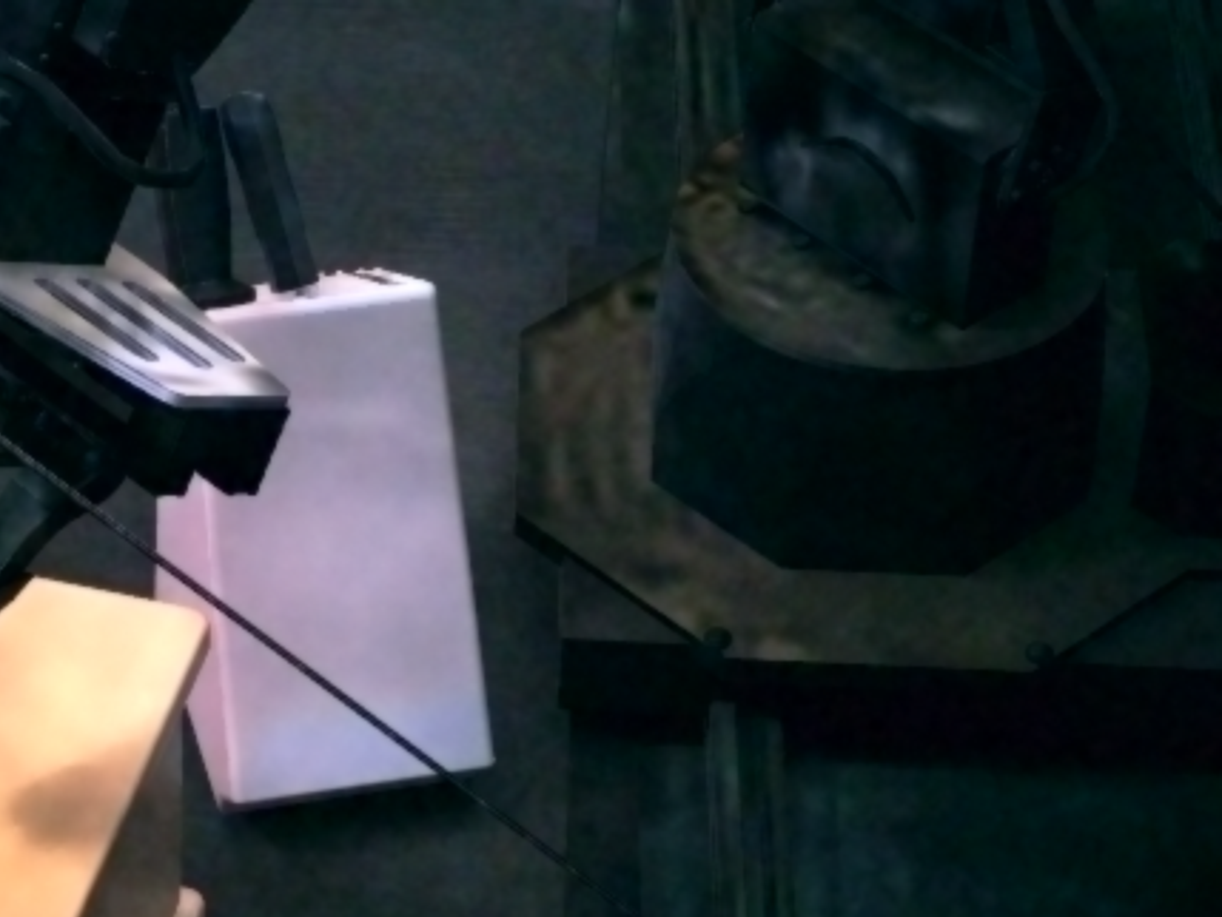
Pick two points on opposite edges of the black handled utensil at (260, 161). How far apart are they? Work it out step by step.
Actual size ≈ 5.6 cm
Edge pixels: (239, 91), (298, 287)
Size in pixels = √((298 − 239)² + (287 − 91)²) = 205 px
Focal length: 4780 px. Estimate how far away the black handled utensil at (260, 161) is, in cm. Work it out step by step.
Depth = focal length × actual size / size in pixels = 4780 × 5.6 / 205 = 130.6 cm
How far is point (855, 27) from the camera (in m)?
1.328
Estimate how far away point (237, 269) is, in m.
1.536
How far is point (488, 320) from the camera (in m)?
1.516
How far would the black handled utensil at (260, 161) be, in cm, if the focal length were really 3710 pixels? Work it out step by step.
Depth = focal length × actual size / size in pixels = 3710 × 5.6 / 205 = 101.3 cm
